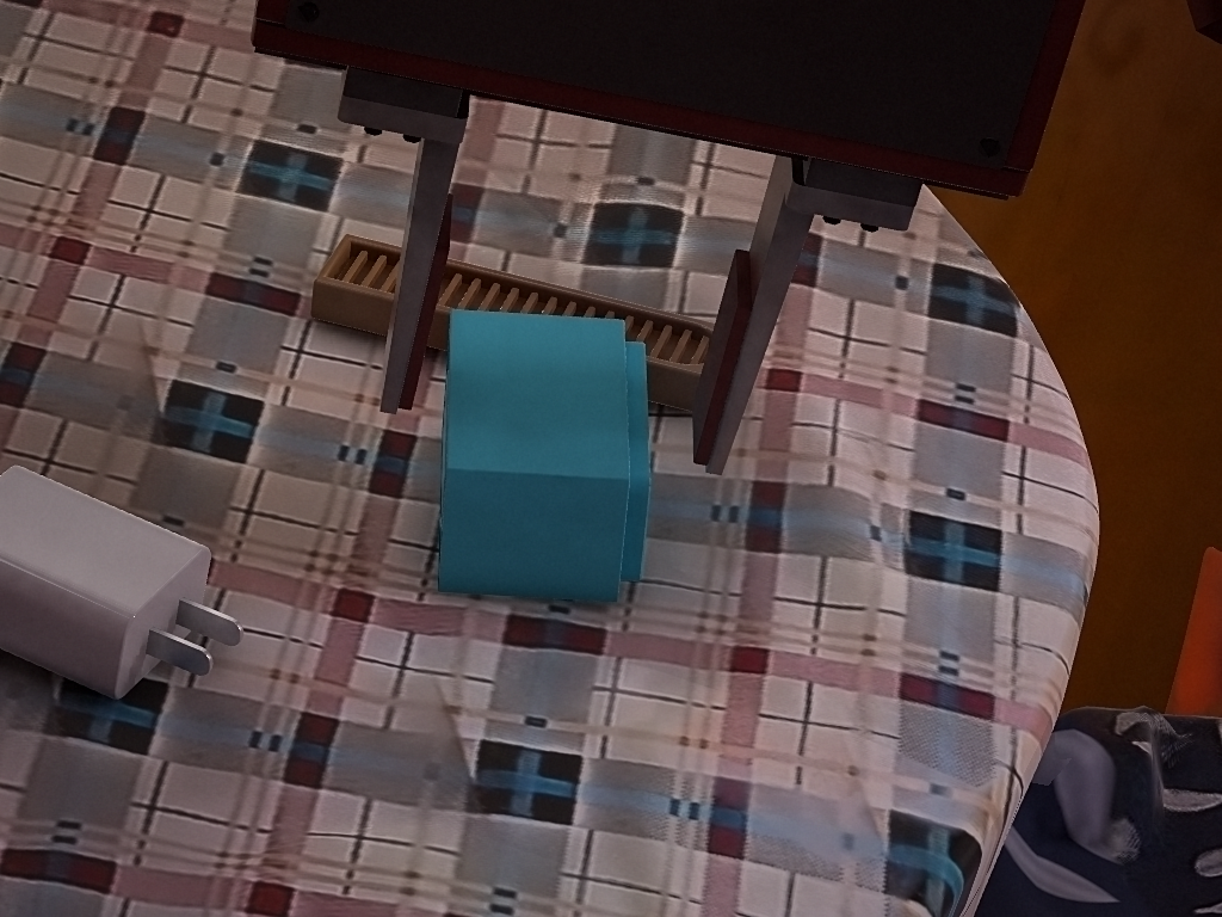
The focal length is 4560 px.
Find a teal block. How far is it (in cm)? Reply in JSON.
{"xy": [506, 516], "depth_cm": 95.8}
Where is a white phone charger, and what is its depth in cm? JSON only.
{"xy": [96, 609], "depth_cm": 90.4}
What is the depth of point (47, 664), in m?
0.914
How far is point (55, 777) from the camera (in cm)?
88.8
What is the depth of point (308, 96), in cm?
113.2
